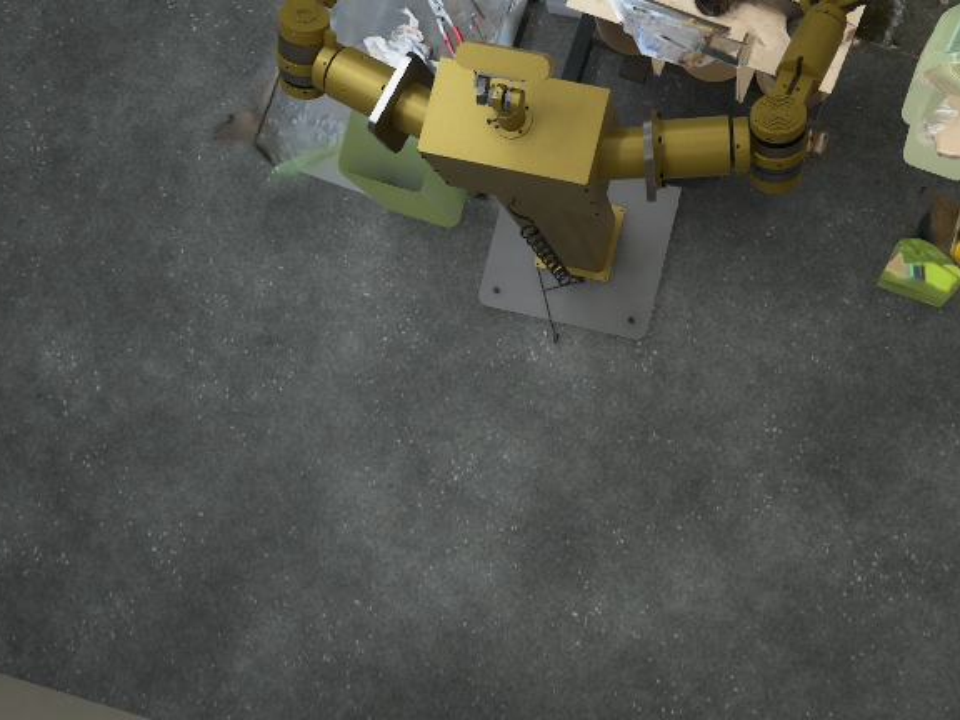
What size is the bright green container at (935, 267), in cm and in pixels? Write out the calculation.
True size ~ 16.9 cm
Edges: (890, 258), (956, 288)
Size in pixels = sqrt((956 - 890)**2 + (288 - 258)**2) = 72 px
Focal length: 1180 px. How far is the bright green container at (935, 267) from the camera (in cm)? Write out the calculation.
Depth = focal length * true size / size in pixels = 1180 * 16.9 / 72 = 277.0 cm
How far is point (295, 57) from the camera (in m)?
2.172
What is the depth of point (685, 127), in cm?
204.2
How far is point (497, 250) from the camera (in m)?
3.048
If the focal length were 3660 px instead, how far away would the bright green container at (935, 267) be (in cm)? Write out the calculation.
Depth = focal length * true size / size in pixels = 3660 * 16.9 / 72 = 859.1 cm
